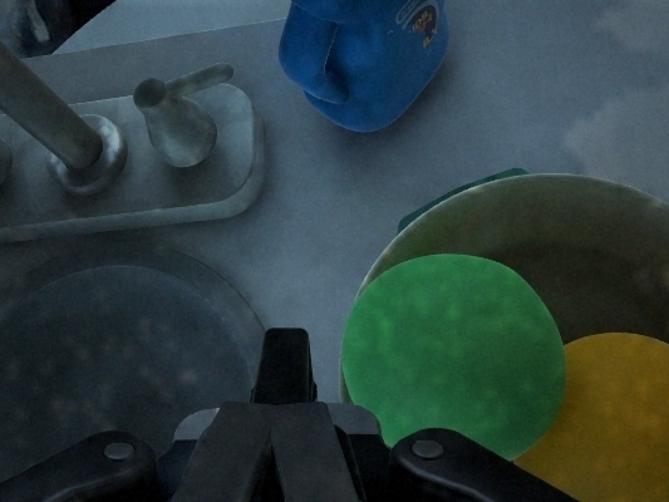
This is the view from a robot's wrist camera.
<question>Pixel [265, 267] vs pixel [448, 442]: is the first one nearer the camera?</question>
<answer>No.</answer>
<question>I need the actual distance from pixel [546, 139] to pixel [638, 121], not the on-screen one. A rough figure will do.</question>
<answer>About 4 centimeters apart.</answer>
<question>What is the distance between pixel [265, 267] and pixel [11, 280], measured point to point? A rough figure will do.</question>
<answer>It's about 12 centimeters.</answer>
<question>Which is more close to camera, pixel [203, 466] or pixel [546, 139]?</question>
<answer>The nearer one is pixel [203, 466].</answer>
<question>What depth does the camera see pixel [638, 121] at? A rough figure will do.</question>
<answer>Its depth is about 35 centimeters.</answer>
<question>Tell me the distance between the camera and pixel [11, 280]. A rough figure will do.</question>
<answer>39 centimeters from the camera.</answer>
<question>If I'm looking through this camera, how far away is pixel [5, 127]? A rough figure will do.</question>
<answer>40 centimeters, roughly.</answer>
<question>If I drew a straight line from pixel [5, 127] to pixel [448, 442], how long would it be? A rough figure will do.</question>
<answer>Somewhere around 33 centimeters.</answer>
